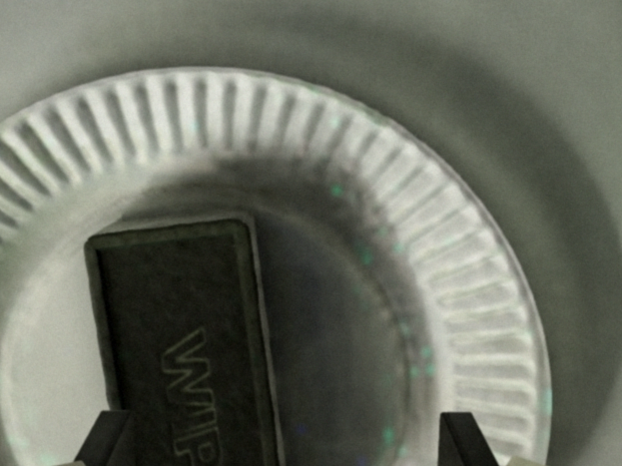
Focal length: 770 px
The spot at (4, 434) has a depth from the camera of 263 millimeters.
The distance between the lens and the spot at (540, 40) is 248 millimeters.
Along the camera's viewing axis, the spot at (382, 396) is 264 millimeters out.
